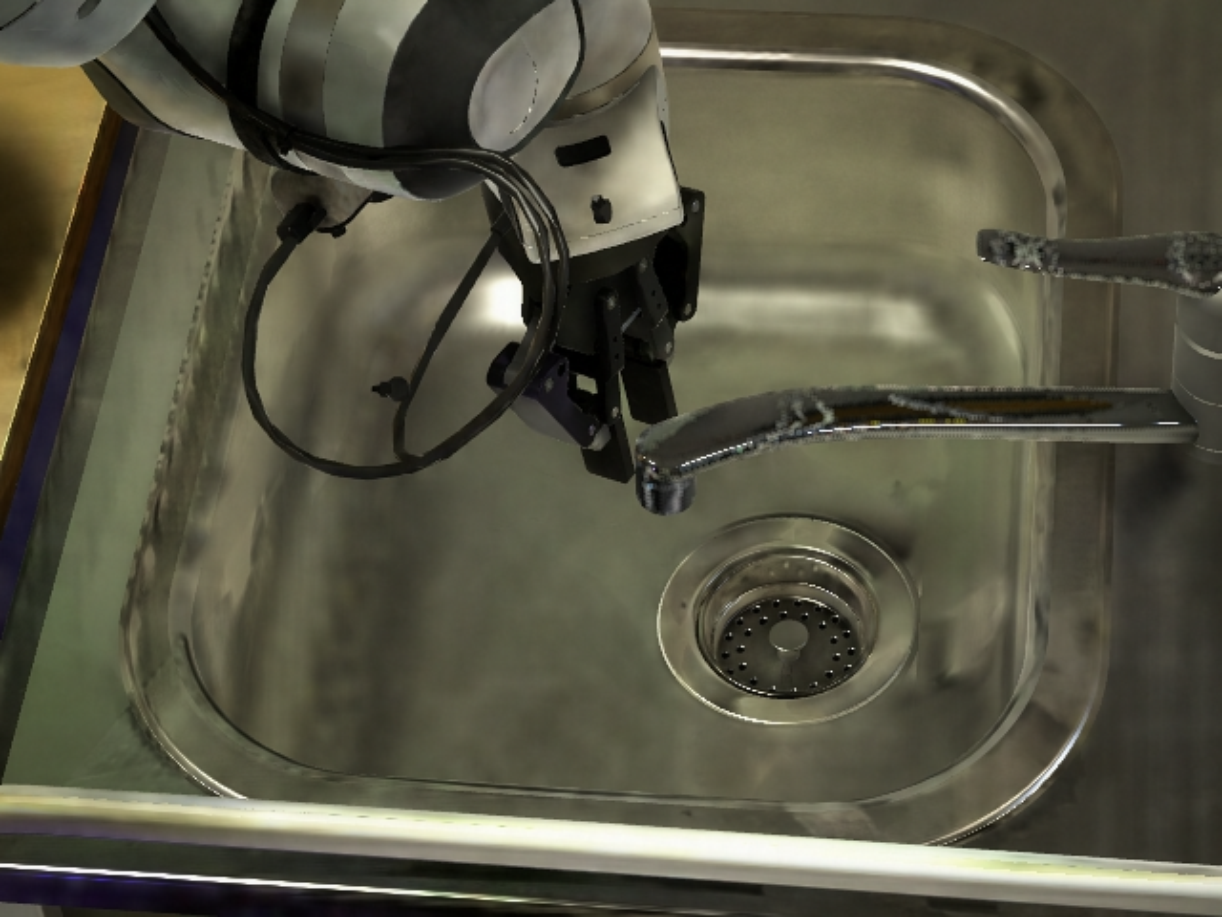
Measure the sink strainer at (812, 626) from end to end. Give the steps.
Physical size: about 8.1 cm
Endpoints: (697, 626), (876, 626)
Size in pixels = 876 - 697 = 179 px
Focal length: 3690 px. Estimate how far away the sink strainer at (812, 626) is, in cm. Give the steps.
Distance = focal length * physical size / size in pixels = 3690 * 8.1 / 179 = 167.0 cm
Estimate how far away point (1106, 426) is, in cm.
147.2
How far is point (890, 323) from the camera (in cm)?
176.5
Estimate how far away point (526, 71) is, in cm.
135.2
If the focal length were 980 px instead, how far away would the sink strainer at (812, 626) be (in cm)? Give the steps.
Distance = focal length * physical size / size in pixels = 980 * 8.1 / 179 = 44.3 cm
